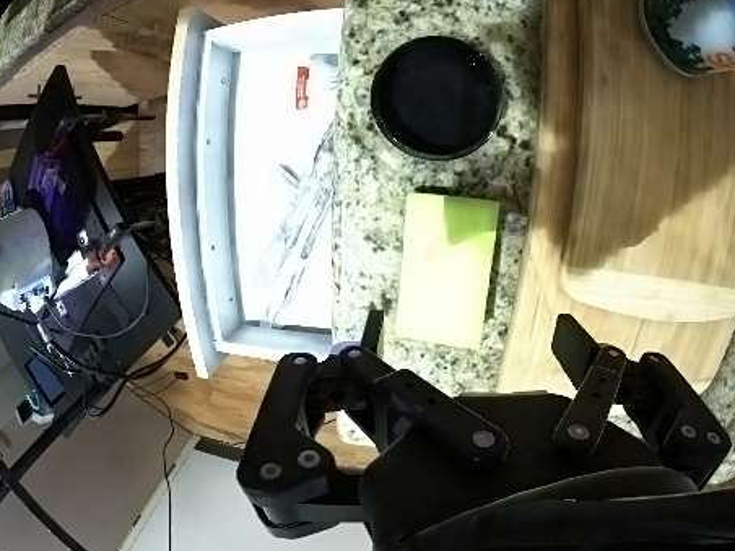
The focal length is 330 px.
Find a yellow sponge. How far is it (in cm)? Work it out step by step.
Pixel: (431, 298)
Opposite edges: (435, 342), (454, 195)
Size in the image = √((454 - 435)² + (342 - 195)²) = 148 px
Real size ≈ 11.4 cm
Distance = focal length · real size / size in the image = 330 · 11.4 / 148 = 25.4 cm
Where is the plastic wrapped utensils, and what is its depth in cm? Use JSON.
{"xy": [303, 228], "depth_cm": 37.4}
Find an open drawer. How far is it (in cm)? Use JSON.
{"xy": [221, 158], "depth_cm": 35.1}
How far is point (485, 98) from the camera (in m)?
0.219
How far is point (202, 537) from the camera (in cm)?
99.8
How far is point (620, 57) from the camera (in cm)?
17.1
